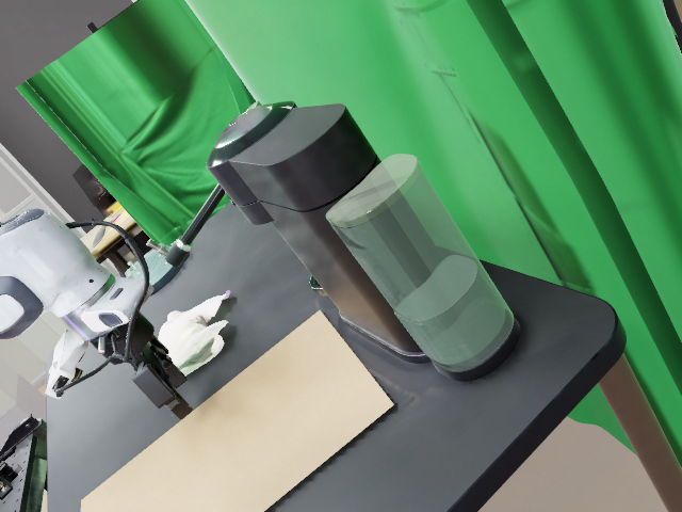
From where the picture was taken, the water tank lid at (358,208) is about 23 inches away.
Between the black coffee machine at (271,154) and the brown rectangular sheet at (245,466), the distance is 15 inches.
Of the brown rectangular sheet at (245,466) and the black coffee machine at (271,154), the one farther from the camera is the brown rectangular sheet.
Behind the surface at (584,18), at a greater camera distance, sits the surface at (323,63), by 20 inches.
